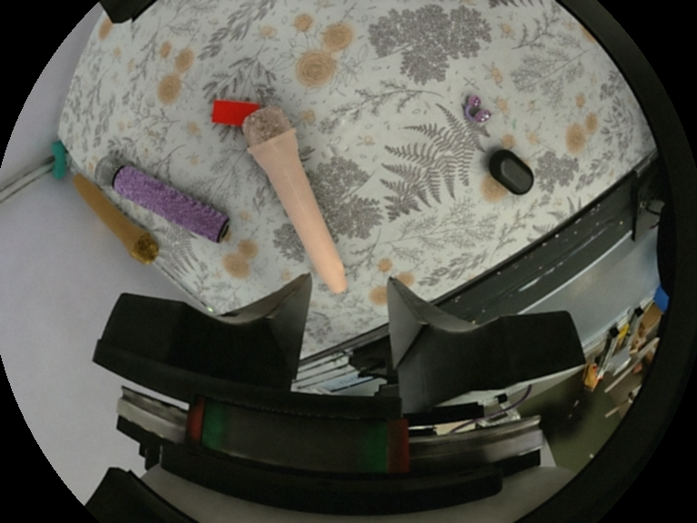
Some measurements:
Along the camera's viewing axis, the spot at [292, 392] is 1.1 in out.
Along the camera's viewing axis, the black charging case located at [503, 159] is 8.3 in out.
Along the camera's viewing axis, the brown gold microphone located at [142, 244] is 11.1 in out.
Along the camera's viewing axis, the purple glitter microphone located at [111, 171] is 8.3 in out.
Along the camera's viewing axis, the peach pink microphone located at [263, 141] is 7.6 in out.
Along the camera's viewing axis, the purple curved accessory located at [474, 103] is 7.5 in out.
